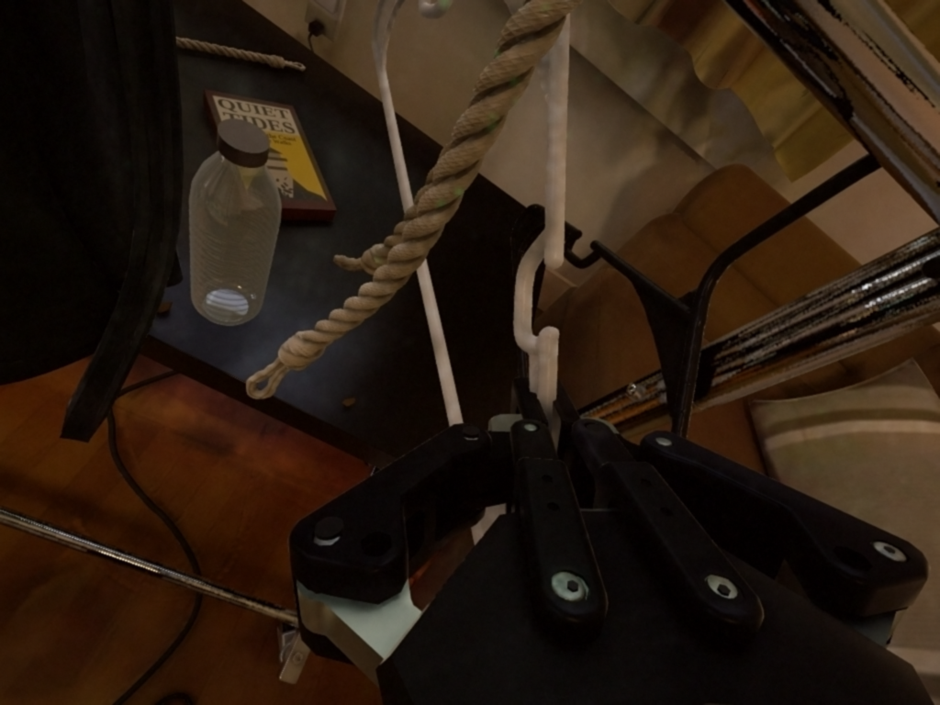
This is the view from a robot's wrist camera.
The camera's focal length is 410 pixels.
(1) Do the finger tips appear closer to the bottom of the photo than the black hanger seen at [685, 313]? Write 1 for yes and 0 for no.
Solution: 1
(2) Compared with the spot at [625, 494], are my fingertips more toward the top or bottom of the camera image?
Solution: top
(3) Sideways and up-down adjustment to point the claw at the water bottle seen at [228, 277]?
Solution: 21.9 centimeters to the left and 1.5 centimeters up
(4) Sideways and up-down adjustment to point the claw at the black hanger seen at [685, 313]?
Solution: 7.6 centimeters to the right and 2.6 centimeters up
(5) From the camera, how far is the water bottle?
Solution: 33.3 centimeters
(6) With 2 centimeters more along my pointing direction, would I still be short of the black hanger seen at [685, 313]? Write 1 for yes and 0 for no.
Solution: 1
